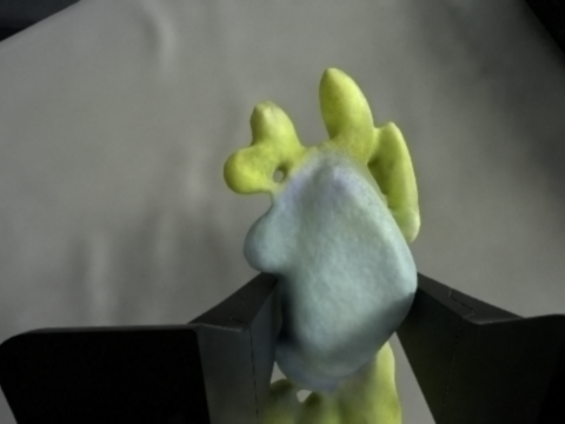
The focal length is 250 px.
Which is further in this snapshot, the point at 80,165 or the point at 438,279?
the point at 80,165

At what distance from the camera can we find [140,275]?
209mm

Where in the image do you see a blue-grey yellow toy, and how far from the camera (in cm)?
(344, 257), 7.2 cm

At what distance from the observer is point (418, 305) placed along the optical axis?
0.072 m

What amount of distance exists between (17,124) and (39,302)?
156 millimetres

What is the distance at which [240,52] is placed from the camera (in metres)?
0.220

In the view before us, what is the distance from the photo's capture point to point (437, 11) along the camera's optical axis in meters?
0.187

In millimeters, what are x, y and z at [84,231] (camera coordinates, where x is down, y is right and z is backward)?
(16, -156, -226)

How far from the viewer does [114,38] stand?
0.813 ft

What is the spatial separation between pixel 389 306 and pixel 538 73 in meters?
0.229

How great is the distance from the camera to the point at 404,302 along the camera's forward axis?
0.074m

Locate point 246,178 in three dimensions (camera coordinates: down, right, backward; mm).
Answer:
(-10, -10, -75)

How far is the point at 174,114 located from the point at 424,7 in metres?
0.223

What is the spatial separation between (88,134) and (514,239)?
34.5 cm

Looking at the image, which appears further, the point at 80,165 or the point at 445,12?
the point at 80,165

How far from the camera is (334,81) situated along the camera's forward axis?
0.237 feet

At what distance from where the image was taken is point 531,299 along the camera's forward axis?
0.149 metres

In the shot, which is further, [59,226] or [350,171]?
[59,226]
